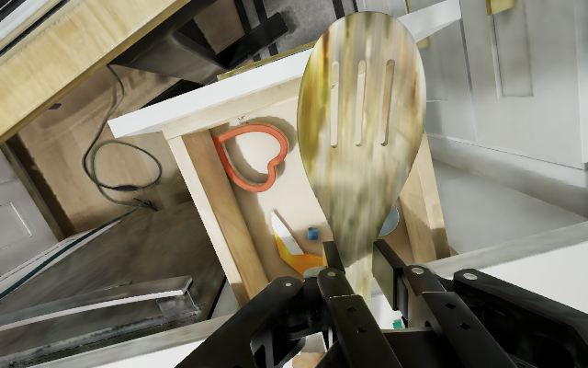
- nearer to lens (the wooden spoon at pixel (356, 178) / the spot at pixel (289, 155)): the wooden spoon at pixel (356, 178)
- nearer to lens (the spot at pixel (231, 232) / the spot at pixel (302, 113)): the spot at pixel (302, 113)
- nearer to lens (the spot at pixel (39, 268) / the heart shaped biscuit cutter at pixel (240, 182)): the heart shaped biscuit cutter at pixel (240, 182)
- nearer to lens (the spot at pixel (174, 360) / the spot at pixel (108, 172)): the spot at pixel (174, 360)
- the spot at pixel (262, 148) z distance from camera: 0.432 m
